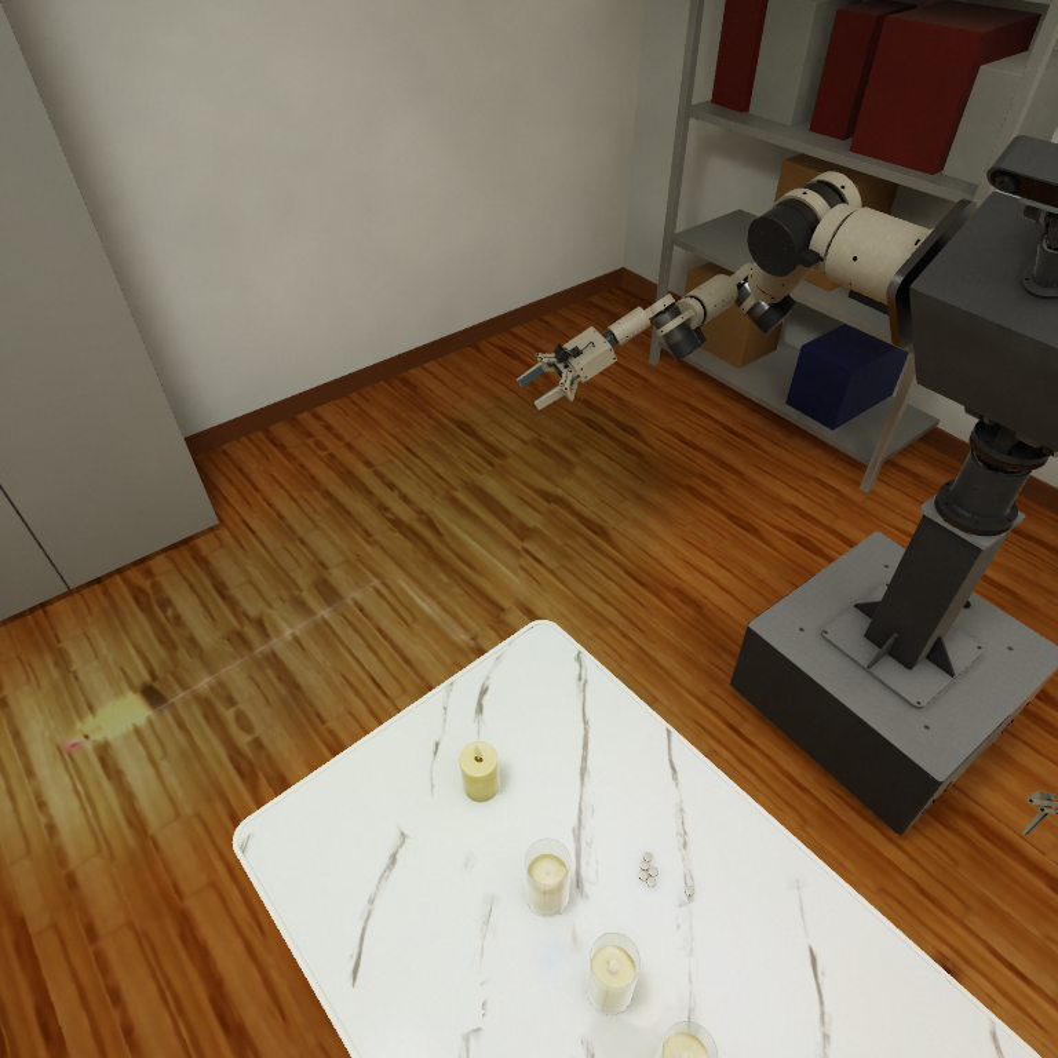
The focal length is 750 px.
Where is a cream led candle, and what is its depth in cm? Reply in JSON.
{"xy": [544, 876], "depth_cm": 85.9}
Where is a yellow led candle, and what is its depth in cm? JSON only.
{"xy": [482, 774], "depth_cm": 93.6}
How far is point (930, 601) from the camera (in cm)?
150.5
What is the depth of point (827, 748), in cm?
169.3
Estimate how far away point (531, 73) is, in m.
2.678
